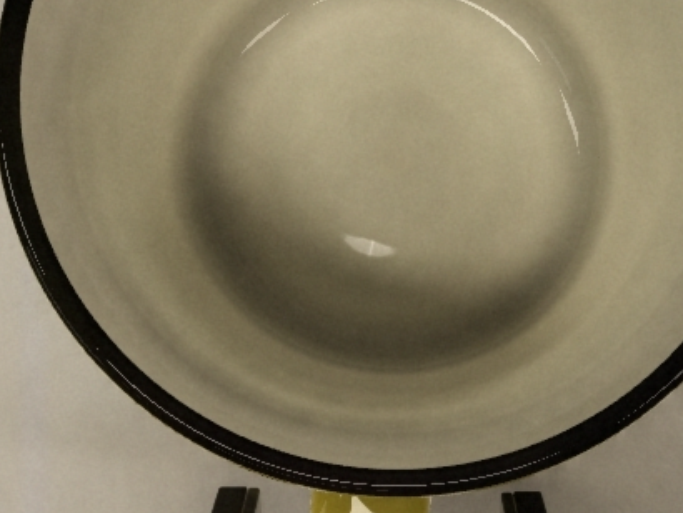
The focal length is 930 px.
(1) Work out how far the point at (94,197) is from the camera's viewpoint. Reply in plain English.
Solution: Roughly 12 centimeters from the viewpoint.
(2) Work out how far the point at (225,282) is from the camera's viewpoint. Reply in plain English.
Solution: Roughly 18 centimeters from the viewpoint.
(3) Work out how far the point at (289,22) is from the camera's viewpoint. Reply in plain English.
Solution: Roughly 19 centimeters from the viewpoint.
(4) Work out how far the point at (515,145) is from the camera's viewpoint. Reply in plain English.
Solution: Roughly 19 centimeters from the viewpoint.
